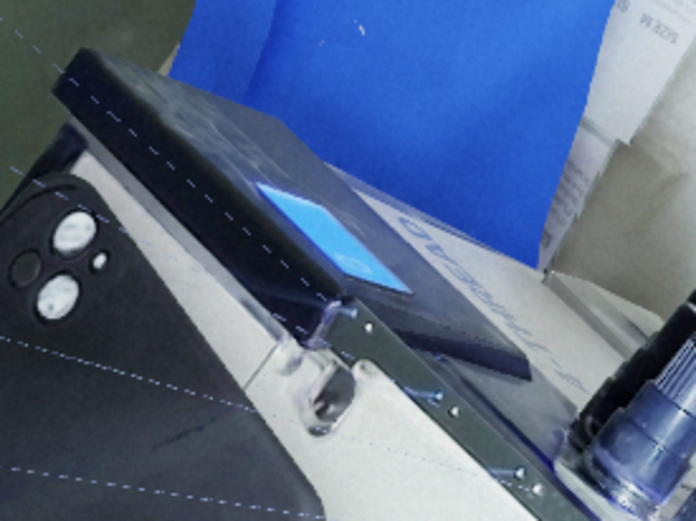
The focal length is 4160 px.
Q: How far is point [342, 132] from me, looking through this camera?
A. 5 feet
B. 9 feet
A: A.
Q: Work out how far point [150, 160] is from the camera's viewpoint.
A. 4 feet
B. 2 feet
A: A.
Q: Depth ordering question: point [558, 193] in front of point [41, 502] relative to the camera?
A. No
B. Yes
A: A.
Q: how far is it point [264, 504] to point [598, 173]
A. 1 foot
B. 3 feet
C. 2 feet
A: A.
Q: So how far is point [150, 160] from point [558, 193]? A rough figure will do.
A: 1 foot
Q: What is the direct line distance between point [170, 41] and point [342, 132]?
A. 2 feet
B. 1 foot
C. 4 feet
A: A.
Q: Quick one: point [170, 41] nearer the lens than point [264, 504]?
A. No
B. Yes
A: A.
